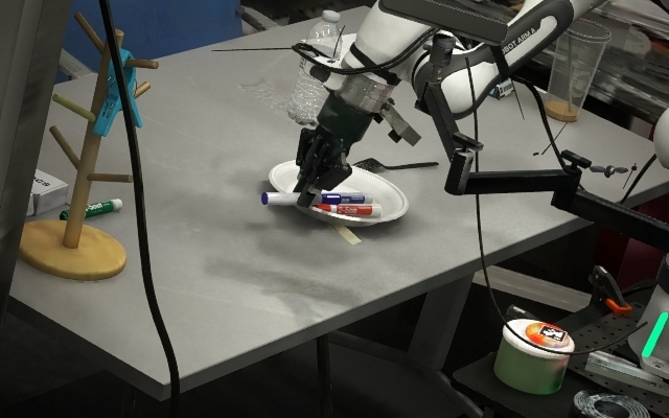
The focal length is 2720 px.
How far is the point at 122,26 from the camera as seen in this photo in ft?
16.437

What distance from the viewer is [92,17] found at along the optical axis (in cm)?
496.2

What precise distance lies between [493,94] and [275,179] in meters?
0.748

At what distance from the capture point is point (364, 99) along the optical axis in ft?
13.175

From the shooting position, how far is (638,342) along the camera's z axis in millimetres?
3932

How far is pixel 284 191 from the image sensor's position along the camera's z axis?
13.791 feet

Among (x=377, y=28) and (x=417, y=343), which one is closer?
(x=377, y=28)

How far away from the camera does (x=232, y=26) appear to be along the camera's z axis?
5128 millimetres

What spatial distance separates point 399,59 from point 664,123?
43.2 centimetres

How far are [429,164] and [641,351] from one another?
716 mm

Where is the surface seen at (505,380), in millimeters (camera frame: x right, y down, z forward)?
(241, 243, 3841)

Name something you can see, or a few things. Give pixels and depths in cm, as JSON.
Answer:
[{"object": "white marker", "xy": [266, 201], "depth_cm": 407.4}, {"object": "wooden stand", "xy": [100, 259], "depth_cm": 387.3}, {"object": "plastic cup", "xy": [578, 68], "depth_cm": 480.1}, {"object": "black fork", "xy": [370, 161], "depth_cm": 443.8}]

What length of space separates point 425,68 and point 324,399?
1217 mm

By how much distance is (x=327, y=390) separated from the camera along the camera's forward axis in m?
5.026

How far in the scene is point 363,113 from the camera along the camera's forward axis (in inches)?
159.28

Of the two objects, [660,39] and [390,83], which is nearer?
[390,83]

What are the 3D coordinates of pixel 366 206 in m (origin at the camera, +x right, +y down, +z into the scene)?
(0.050, -0.004, 4.252)

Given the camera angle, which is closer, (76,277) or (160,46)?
(76,277)
